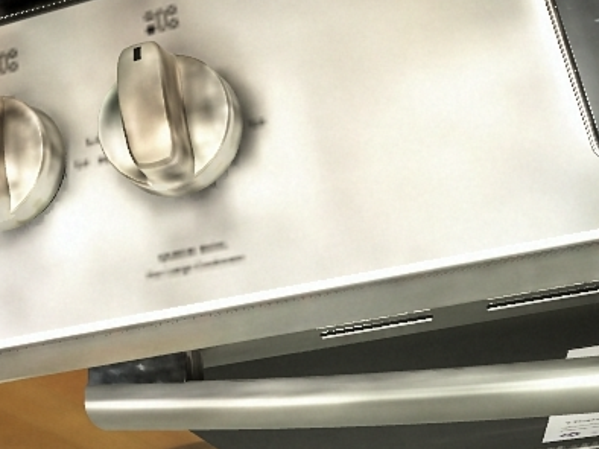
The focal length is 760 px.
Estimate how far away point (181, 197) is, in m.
0.278
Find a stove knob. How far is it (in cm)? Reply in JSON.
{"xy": [164, 116], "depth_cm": 24.5}
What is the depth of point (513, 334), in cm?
41.9
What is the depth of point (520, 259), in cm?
24.3
